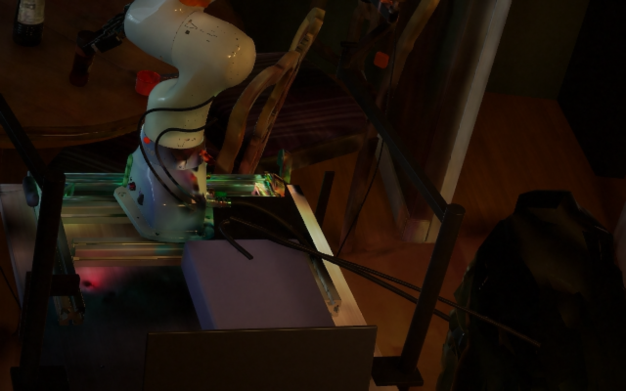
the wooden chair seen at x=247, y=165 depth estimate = 347 cm
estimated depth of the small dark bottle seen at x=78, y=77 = 328 cm
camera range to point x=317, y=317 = 265 cm
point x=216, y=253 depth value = 275 cm
